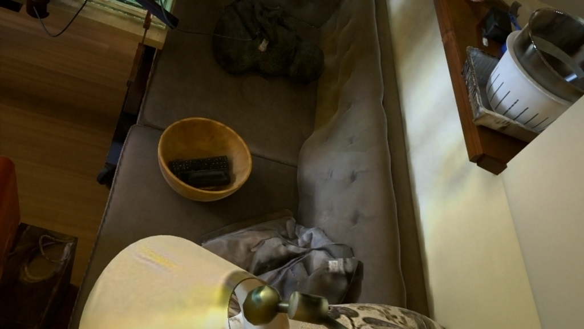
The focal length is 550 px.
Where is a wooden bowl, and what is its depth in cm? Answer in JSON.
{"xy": [194, 143], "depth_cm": 173.4}
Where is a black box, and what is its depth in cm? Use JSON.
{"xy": [494, 17], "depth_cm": 164.1}
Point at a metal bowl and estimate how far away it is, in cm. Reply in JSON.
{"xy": [564, 87], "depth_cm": 122.1}
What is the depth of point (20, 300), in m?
1.450
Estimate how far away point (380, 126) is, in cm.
175.0
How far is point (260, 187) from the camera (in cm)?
180.3
